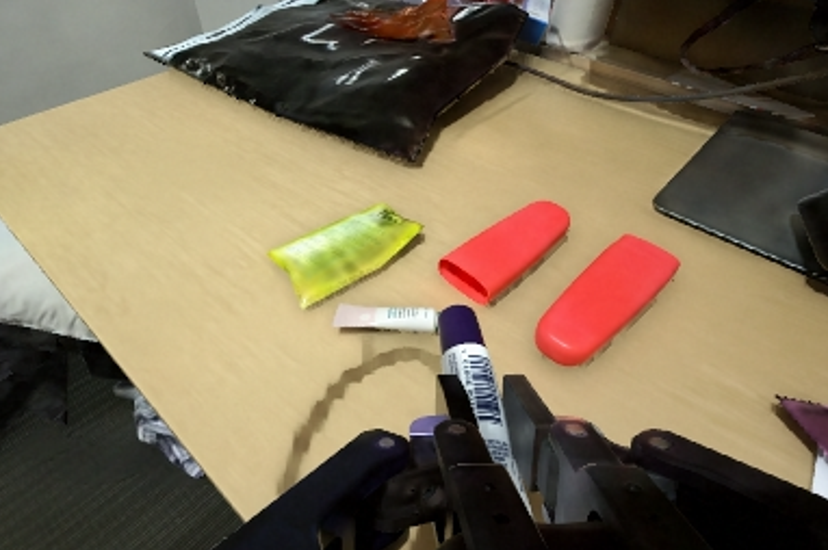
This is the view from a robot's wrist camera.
Query: How much jaw opening does the red case @ (644,273) require (centimeters)? Format: JSON
Result: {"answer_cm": 4}
Query: Length of the yellow packet @ (315,271) (centimeters)? Format: JSON
Result: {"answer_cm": 9}
Query: Now find how far the black plastic bag @ (371,92) is from the red case @ (644,273). Report lengths in centimeters. Format: JSON
Result: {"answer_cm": 29}
Query: Tell me the distance from the camera to the yellow packet @ (315,271). Report lengths in centimeters. Format: JSON
Result: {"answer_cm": 31}
